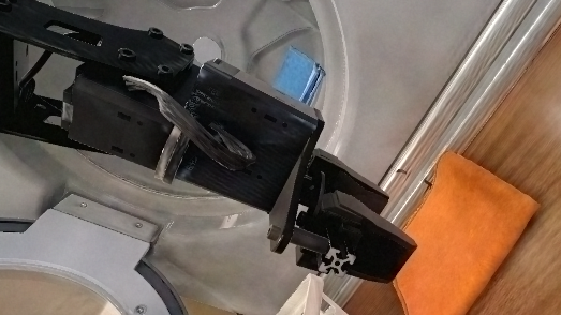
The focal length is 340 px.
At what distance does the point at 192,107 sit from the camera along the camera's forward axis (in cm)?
13.4

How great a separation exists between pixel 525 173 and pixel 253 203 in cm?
14.5

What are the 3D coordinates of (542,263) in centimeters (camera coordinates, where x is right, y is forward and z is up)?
(11.8, 12.3, -4.7)

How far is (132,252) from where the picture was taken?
0.30 meters

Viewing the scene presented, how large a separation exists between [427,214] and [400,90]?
93mm

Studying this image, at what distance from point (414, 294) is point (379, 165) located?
10.3 cm

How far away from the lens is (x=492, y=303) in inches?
5.50

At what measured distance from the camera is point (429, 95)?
23.0cm

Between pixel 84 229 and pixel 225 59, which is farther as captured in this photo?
pixel 225 59

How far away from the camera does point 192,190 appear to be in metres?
0.34

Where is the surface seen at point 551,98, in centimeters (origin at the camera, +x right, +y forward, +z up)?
(15.8, 16.4, 3.6)

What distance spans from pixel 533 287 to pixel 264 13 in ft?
1.01

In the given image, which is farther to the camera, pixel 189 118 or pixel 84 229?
pixel 84 229

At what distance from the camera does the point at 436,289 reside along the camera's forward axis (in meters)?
0.17

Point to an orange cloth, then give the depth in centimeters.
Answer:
(459, 199), 19.6 centimeters

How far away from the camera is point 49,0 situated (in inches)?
12.07

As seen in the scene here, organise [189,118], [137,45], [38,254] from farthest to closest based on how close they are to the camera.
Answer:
[38,254]
[137,45]
[189,118]

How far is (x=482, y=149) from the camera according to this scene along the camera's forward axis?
20.8cm
